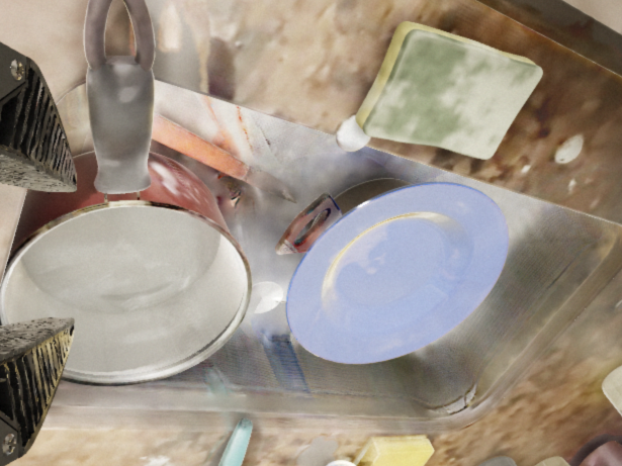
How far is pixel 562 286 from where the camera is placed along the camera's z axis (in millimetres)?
658

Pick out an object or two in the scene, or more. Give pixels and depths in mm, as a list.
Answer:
- blue plate (439, 252): 617 mm
- orange handled knife (258, 177): 554 mm
- teal squeegee (240, 435): 554 mm

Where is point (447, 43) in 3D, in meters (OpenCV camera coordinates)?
(0.080, -0.110, 0.352)

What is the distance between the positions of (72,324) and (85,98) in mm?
323

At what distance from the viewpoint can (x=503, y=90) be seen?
38.7 cm

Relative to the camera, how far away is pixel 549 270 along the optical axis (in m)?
0.676

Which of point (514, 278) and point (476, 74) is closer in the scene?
point (476, 74)

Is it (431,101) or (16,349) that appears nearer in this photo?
(16,349)

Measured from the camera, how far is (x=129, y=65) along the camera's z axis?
0.304 meters

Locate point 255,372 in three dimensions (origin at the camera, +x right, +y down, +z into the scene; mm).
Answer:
(-59, 149, 646)

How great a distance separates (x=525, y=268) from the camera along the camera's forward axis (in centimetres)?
70.4

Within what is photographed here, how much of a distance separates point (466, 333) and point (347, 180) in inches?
11.43

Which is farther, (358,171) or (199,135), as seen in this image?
(358,171)

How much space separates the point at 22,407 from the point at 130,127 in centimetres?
22.0

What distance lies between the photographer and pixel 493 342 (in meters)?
0.725

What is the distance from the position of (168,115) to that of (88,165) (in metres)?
0.076

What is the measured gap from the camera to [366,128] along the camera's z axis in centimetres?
37.2

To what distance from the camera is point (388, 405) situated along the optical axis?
70.4 cm
